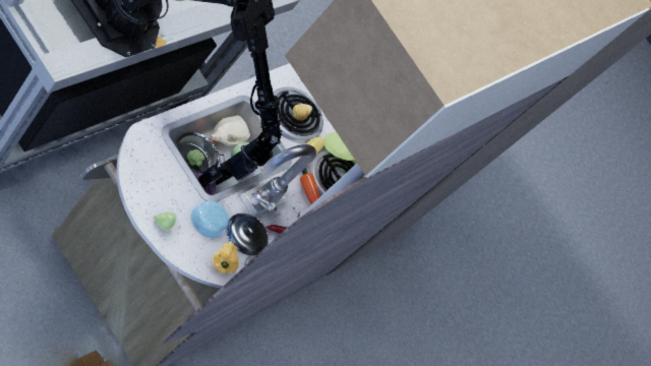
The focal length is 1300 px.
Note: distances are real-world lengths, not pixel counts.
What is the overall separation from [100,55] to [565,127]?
1995 millimetres

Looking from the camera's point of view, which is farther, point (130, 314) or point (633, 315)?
point (633, 315)

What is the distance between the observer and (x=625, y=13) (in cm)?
243.6

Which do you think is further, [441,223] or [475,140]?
[441,223]

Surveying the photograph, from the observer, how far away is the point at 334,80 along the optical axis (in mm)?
2214

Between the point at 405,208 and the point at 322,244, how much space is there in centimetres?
42.9

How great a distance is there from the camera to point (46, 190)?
10.141 ft

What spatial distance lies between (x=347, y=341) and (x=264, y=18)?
112.4cm

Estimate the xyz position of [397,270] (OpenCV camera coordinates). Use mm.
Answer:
(195, 239, 3530)

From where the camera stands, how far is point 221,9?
2831 millimetres

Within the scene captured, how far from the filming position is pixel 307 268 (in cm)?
297.8

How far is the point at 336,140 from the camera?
112.72 inches

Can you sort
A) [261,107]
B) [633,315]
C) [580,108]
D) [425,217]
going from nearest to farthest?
[261,107], [425,217], [633,315], [580,108]

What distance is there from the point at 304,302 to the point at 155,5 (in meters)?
1.005

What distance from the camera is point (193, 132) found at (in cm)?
272.3

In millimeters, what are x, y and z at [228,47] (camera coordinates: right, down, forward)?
(-236, -329, 3154)

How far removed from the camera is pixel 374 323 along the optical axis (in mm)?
3405
